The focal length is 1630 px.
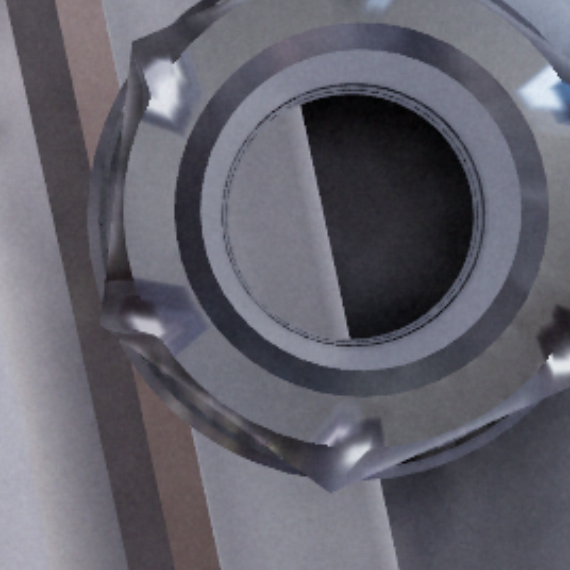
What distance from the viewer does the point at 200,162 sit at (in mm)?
77

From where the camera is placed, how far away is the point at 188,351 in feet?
0.25

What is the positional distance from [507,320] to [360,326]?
0.03 m

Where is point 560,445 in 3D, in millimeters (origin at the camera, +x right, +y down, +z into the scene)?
(17, 10, 102)

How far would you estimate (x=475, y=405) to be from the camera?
0.08 meters

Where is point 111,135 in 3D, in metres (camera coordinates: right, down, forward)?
(-0.010, -0.009, 0.098)

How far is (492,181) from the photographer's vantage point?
8.8 centimetres

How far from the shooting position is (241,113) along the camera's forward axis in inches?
3.18

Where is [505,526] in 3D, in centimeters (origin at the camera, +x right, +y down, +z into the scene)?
(1.4, 1.5, 10.2)

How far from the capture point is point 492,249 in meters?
0.09

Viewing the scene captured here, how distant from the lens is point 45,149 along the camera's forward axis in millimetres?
439

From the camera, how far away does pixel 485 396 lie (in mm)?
76

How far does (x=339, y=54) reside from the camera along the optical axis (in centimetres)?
7.8
